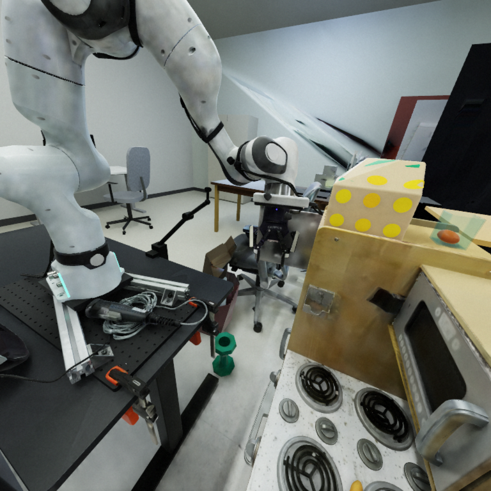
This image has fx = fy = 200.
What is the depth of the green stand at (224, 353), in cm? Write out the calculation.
Actual size ≈ 25.0 cm
Edge pixels: (222, 376), (226, 331)
Apparent size = √((226 - 222)² + (376 - 331)²) = 45 px
Distance = focal length × actual size / apparent size = 200 × 25.0 / 45 = 111.1 cm
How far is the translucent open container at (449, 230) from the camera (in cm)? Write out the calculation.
Actual size ≈ 9.9 cm
Edge pixels: (448, 247), (465, 212)
Apparent size = √((465 - 448)² + (247 - 212)²) = 39 px
Distance = focal length × actual size / apparent size = 200 × 9.9 / 39 = 50.8 cm
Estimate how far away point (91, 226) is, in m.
0.519
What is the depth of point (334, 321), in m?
0.574
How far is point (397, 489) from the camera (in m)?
0.409
